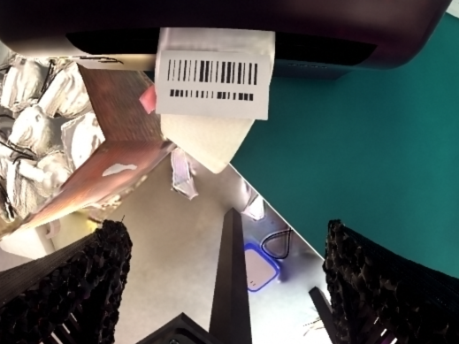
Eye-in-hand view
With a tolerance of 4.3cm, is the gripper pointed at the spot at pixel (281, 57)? no
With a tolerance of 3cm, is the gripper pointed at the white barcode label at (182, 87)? no
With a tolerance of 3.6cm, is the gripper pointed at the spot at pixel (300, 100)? no
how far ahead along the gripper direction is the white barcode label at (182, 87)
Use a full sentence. The along-axis distance from the fingertips to the white barcode label at (182, 87) works out to 2.5in.
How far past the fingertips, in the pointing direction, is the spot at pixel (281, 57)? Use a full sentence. The axial distance from the jaws to the spot at pixel (281, 57) is 3.2in.
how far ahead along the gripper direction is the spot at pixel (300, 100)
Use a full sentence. The fingertips would draw level with the spot at pixel (300, 100) after a forward move of 6.1in.
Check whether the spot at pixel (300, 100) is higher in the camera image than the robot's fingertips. Yes.
